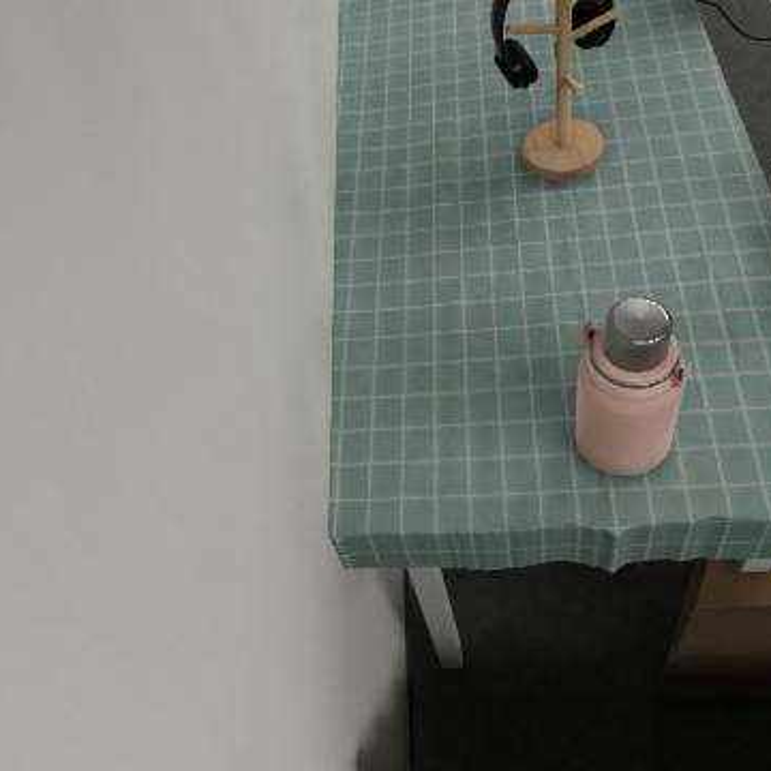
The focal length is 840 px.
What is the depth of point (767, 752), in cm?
141.9
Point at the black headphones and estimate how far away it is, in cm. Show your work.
Position in the image: (510, 61)
Edge pixels: (492, 10), (525, 89)
Span in pixels = sqrt((525 - 492)^2 + (89 - 10)^2) = 86 px
Physical span ≈ 11.4 cm
Depth = focal length * physical span / span in pixels = 840 * 11.4 / 86 = 111.3 cm
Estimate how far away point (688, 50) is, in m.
1.325
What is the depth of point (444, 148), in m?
1.300
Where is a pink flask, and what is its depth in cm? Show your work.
Position in the image: (637, 435)
Edge pixels: (578, 392), (678, 412)
Span in pixels = sqrt((678 - 578)^2 + (412 - 392)^2) = 102 px
Physical span ≈ 10.5 cm
Depth = focal length * physical span / span in pixels = 840 * 10.5 / 102 = 86.5 cm
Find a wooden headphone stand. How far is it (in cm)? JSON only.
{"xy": [568, 140], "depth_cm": 121.6}
